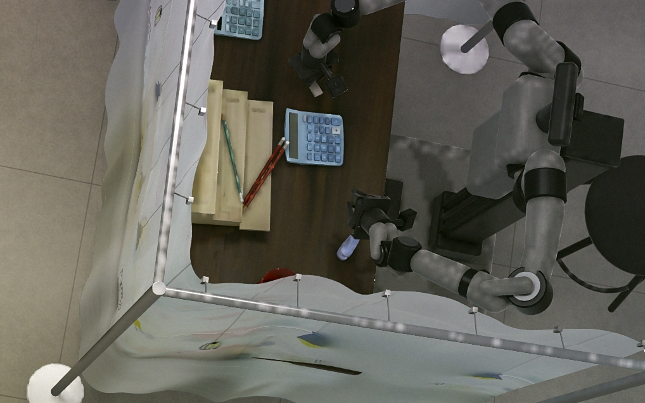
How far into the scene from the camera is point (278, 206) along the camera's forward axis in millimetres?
4304

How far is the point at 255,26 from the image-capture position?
437.2cm

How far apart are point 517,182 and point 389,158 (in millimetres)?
1097

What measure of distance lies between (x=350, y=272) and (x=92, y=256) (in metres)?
0.912

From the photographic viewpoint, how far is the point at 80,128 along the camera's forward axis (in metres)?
4.987

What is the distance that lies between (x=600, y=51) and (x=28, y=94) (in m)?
1.677

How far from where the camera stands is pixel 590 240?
489.6 centimetres

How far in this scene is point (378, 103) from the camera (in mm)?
4418

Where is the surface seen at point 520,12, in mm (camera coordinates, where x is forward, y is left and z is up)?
(3935, -422, 403)

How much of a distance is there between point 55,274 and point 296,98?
36.88 inches

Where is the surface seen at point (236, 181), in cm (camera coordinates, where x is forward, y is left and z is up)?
(416.1, 19.5, 4.5)

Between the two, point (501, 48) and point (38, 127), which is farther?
point (501, 48)

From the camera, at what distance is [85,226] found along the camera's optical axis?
4935mm

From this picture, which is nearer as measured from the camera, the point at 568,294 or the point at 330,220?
the point at 330,220

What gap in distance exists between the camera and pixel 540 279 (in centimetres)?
373.9

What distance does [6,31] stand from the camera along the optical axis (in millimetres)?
4992

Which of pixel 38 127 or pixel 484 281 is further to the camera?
pixel 38 127

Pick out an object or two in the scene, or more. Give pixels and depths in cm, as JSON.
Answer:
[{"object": "blue calculator", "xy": [313, 132], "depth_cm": 434.4}, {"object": "light wooden tiered shelf", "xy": [245, 130], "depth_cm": 419.8}, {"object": "teal green pencil", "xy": [239, 190], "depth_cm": 415.5}, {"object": "lilac mini stapler", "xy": [348, 250], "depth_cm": 428.0}, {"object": "red pencil", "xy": [258, 177], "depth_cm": 423.2}]
